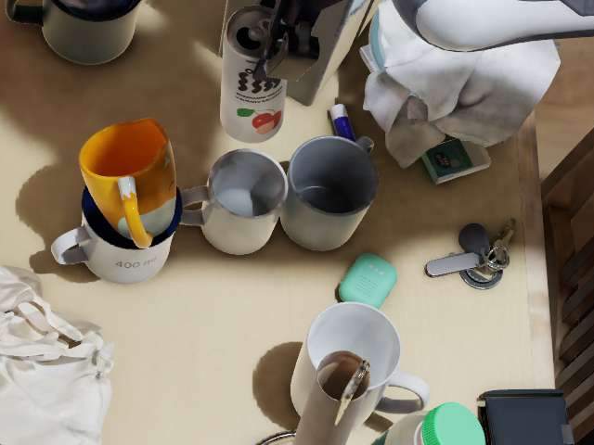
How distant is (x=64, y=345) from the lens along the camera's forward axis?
1.947 m

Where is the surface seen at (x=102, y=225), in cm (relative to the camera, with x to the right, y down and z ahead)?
(-19.1, 0.3, 207.5)

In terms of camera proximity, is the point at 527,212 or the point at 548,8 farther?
the point at 527,212

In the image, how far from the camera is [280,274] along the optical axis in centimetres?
208.9

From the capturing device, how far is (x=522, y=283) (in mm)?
2130

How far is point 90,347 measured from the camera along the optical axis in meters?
1.911

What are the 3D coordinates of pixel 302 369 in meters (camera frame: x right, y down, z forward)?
(0.005, 0.136, 1.951)

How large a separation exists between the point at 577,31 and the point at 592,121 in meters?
1.640

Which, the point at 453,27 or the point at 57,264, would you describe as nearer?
the point at 453,27

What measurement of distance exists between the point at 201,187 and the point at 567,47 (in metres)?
1.299

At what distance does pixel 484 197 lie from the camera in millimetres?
2168

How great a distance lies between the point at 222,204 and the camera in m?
2.107

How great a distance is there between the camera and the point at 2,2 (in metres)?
2.177

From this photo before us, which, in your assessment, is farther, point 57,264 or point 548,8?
point 57,264

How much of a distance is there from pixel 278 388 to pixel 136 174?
26.4 centimetres

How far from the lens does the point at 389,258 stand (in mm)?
2118

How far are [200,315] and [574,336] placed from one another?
46.7cm

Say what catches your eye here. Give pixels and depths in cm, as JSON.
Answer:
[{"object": "orange mug", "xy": [122, 178], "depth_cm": 191.8}, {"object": "dark cup", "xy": [109, 39], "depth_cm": 212.1}, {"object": "keys", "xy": [478, 248], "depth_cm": 212.3}, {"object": "grey cup", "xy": [322, 221], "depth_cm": 204.1}]
